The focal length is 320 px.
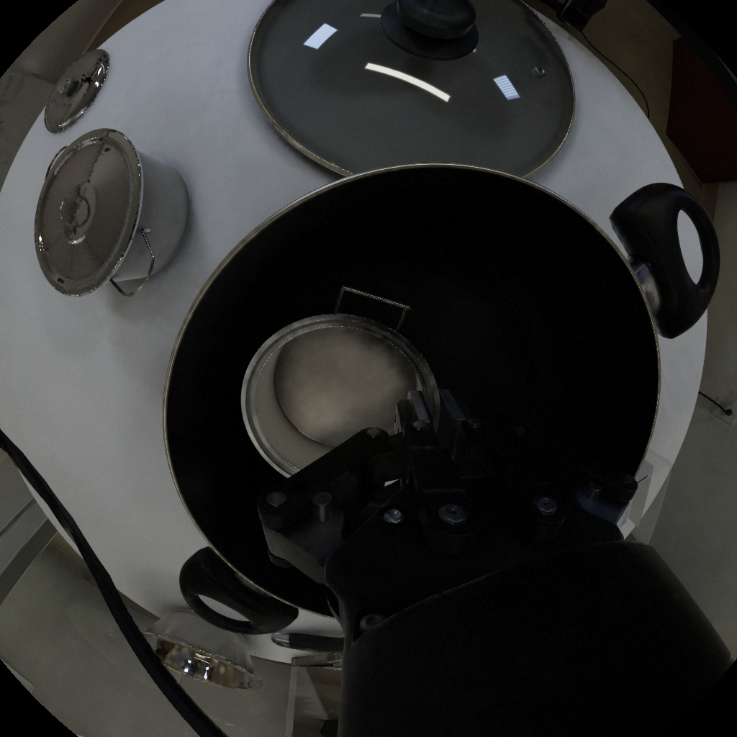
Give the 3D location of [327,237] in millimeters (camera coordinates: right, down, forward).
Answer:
(-22, -72, 167)

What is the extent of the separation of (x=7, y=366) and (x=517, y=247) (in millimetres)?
508

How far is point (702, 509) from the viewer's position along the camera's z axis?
1.911 feet

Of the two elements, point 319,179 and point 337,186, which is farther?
point 319,179

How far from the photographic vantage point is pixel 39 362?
205 millimetres

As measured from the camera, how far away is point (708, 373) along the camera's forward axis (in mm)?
725

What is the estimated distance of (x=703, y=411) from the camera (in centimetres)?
71.1

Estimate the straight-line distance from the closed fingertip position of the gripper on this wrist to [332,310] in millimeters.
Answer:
85

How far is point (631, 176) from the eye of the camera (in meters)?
0.17

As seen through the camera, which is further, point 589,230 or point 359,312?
point 359,312

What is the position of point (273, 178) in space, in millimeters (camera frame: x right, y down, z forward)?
(-61, -122, 177)

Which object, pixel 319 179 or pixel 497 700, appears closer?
pixel 497 700

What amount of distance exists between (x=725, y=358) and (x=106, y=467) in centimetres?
163.1

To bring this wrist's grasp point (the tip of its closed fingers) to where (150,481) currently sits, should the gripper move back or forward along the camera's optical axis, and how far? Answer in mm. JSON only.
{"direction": "forward", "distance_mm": 76}

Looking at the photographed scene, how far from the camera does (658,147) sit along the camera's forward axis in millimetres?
163

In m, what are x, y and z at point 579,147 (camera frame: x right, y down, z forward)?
(0.163, -0.170, 0.170)

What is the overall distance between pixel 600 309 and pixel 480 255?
0.271 ft

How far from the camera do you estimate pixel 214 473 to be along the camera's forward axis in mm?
156

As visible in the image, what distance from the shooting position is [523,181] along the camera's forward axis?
87 millimetres

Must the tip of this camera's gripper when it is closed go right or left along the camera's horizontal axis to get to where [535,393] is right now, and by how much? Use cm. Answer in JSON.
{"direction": "right", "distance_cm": 9.8}

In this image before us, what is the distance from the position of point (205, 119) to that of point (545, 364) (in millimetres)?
305

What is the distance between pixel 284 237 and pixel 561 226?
0.12 metres

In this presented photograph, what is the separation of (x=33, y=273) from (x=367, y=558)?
14.27 inches

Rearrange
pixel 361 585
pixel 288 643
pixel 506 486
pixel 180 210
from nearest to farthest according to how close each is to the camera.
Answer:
pixel 361 585 < pixel 506 486 < pixel 180 210 < pixel 288 643

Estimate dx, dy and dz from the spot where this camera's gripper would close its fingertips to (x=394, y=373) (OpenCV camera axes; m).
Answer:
(-0.016, -0.017, 0.017)

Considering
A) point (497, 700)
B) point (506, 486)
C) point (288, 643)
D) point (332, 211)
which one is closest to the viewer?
point (497, 700)

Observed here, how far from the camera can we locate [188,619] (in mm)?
293
